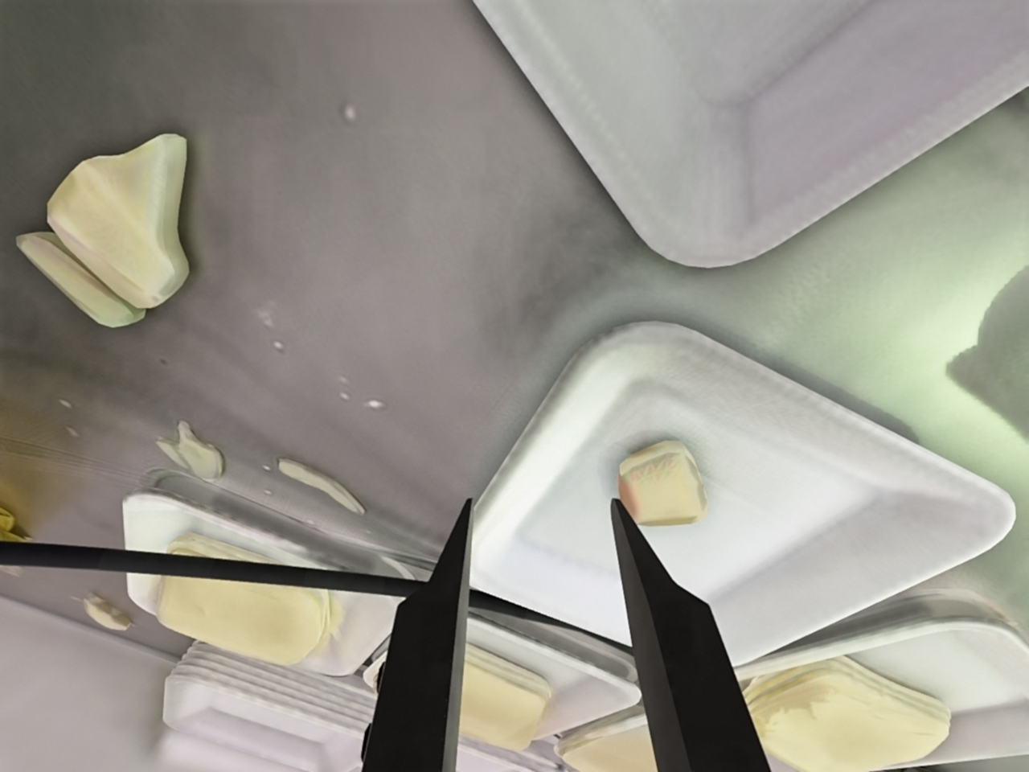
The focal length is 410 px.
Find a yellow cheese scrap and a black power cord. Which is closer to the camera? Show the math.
Yellow cheese scrap: at (129, 237), depth ≈ 12.3 cm
Black power cord: at (241, 574), depth ≈ 17.3 cm
Compare the depths: 12.3 < 17.3
Closer: yellow cheese scrap
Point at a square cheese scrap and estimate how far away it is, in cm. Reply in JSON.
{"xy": [654, 490], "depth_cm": 14.9}
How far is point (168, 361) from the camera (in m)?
0.160
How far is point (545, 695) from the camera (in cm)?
26.2
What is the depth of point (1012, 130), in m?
0.090
